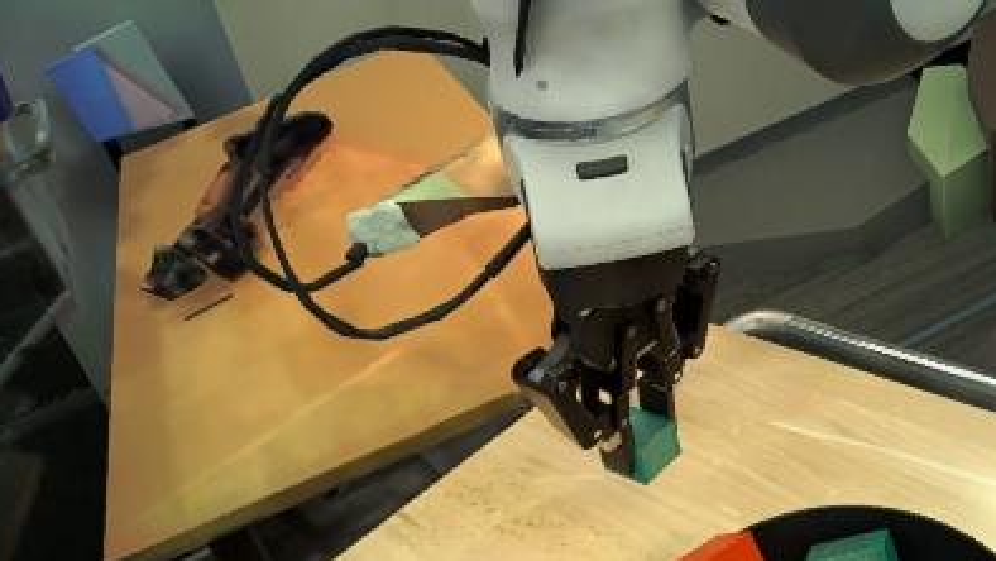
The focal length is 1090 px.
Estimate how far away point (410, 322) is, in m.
0.46
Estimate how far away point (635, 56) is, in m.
0.43
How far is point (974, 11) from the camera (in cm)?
40.7
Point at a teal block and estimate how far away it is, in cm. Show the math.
Pixel: (655, 428)
Endpoints: (655, 414), (655, 477)
Size in the image = 477 - 414 = 63 px
Physical size: about 3.5 cm
Depth = focal length * physical size / size in the image = 1090 * 3.5 / 63 = 60.6 cm
